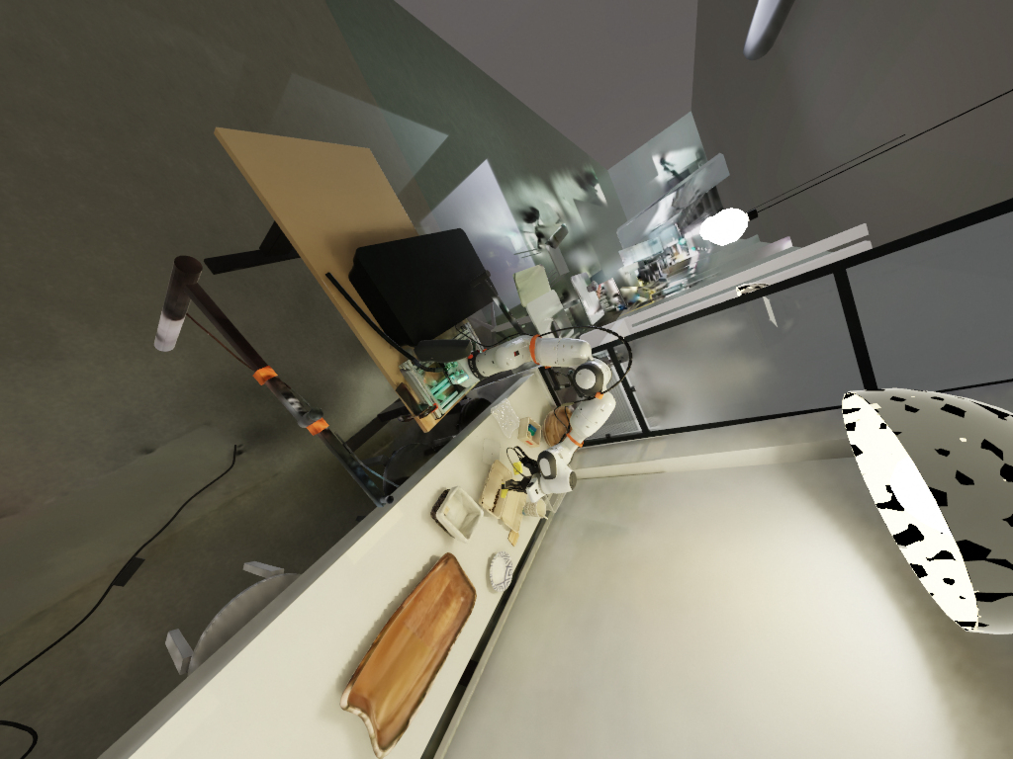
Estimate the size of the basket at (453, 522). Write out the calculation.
Actual span ≈ 19.7 cm
Edges: (439, 496), (474, 531)
Apparent span = √((474 − 439)² + (531 − 496)²) = 49 px
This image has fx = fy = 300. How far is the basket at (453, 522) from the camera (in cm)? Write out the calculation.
Distance from the camera = focal length × actual span ÷ apparent span = 300 × 19.7 ÷ 49 = 120.6 cm
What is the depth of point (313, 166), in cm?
118.0
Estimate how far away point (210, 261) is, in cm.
142.4
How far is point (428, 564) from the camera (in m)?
1.111
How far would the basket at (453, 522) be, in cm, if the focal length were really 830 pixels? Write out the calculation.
Distance from the camera = focal length × actual span ÷ apparent span = 830 × 19.7 ÷ 49 = 333.7 cm
